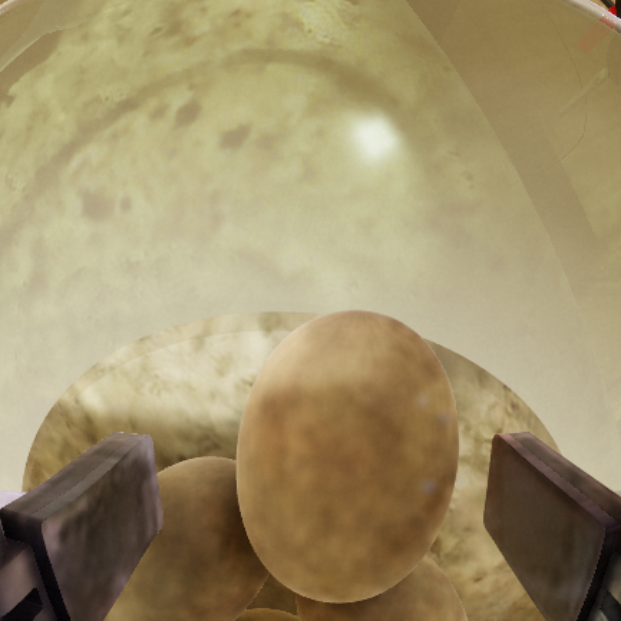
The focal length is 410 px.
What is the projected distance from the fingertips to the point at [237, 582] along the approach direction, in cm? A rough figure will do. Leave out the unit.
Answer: 1
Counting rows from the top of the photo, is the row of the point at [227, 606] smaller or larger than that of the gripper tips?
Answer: Larger
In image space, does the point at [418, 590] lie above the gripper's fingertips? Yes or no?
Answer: No
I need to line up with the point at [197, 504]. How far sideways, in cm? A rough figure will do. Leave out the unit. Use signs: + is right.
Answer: -3
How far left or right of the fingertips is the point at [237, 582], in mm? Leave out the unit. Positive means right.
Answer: -22
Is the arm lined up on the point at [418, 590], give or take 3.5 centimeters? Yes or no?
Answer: No
